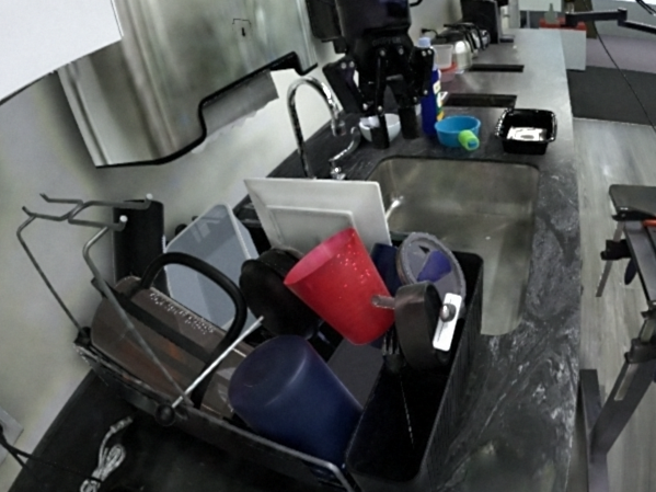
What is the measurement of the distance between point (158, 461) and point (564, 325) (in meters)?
0.60

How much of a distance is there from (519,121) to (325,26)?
1.901ft

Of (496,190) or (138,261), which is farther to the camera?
(496,190)

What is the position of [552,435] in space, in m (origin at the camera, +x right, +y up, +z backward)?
(0.248, -0.219, -0.388)

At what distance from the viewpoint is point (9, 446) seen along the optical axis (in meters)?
0.32

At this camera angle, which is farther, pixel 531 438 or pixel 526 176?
pixel 526 176

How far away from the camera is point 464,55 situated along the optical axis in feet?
5.06

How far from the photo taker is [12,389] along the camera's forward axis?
1.335 ft

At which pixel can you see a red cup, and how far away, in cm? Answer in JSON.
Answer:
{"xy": [341, 276], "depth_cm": 33.4}

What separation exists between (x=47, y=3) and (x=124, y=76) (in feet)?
0.70

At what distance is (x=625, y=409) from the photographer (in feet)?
2.58

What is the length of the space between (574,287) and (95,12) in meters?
0.65

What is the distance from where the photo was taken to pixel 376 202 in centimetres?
44.3

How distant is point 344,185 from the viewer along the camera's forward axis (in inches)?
17.58

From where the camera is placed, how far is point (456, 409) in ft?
1.25

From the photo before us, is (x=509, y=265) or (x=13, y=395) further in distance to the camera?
(x=509, y=265)

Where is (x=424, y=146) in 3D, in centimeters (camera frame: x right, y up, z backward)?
(24.6, 26.2, -104.1)

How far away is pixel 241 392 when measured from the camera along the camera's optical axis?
0.32 metres
